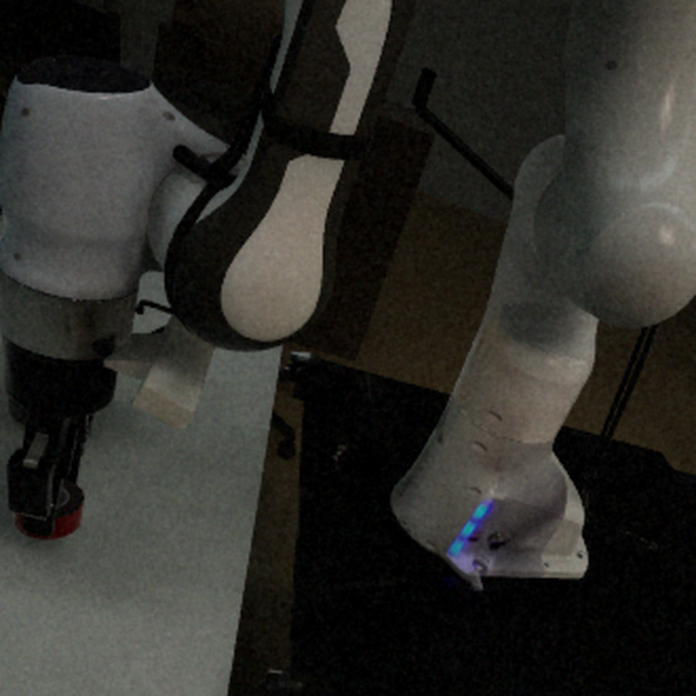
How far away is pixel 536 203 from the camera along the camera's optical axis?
1.892ft

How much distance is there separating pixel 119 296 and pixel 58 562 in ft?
0.888

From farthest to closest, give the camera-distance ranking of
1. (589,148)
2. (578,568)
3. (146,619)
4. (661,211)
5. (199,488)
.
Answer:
(199,488), (578,568), (146,619), (589,148), (661,211)

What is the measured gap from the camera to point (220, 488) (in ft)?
2.480

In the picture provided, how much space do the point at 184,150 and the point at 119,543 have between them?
369 millimetres

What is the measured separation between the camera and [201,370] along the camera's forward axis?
53.7cm

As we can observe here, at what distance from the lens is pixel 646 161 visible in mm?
476

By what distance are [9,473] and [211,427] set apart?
0.361 m

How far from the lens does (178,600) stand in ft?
1.982

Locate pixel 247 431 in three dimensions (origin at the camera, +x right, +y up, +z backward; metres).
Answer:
(-0.123, -0.109, -0.867)

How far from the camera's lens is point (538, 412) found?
0.600m

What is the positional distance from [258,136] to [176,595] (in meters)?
0.405

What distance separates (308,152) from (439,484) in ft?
1.187

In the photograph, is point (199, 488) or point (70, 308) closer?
point (70, 308)

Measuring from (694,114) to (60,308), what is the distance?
44.6 centimetres

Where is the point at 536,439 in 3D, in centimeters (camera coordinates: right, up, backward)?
(17.5, -8.7, -61.7)

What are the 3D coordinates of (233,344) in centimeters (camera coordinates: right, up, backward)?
(-7.1, -0.1, -44.8)

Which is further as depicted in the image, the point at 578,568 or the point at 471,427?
the point at 578,568

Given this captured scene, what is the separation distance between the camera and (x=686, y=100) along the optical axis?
481mm

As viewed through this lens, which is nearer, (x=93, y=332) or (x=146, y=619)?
(x=93, y=332)

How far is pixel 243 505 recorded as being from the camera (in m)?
0.742

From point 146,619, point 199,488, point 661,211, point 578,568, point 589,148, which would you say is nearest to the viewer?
point 661,211

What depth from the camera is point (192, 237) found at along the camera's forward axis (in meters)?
0.421
